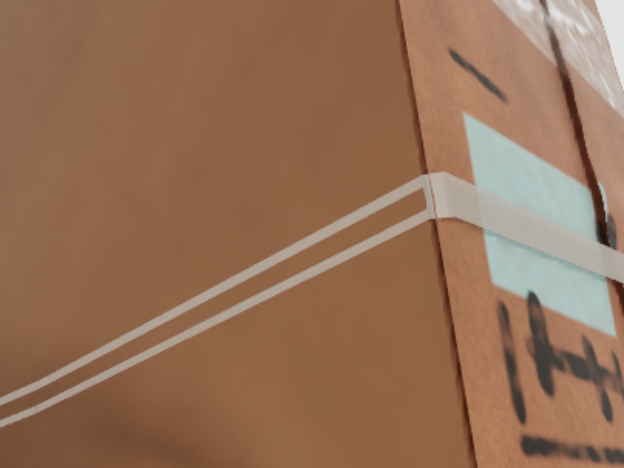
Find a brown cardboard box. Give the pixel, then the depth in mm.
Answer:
(416,260), 145 mm

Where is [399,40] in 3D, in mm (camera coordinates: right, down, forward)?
(19, -40, 167)

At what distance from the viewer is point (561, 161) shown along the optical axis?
0.21m

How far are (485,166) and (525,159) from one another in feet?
0.08

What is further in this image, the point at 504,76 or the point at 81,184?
the point at 81,184

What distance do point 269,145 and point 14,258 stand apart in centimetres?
12.3

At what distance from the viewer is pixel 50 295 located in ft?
0.79

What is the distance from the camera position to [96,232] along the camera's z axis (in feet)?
0.77

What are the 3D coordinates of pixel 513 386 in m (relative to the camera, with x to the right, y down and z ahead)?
(0.038, 0.029, 0.142)

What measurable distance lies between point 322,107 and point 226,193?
34 mm

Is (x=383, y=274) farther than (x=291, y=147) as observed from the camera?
No

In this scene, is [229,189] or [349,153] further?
[229,189]

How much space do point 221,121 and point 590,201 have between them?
106mm

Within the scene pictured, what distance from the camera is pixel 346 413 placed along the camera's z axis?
145 millimetres

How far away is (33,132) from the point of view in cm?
28.7

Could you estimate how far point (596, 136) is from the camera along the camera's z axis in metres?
0.24

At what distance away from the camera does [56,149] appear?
270 millimetres

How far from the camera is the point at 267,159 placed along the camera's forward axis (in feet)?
0.61
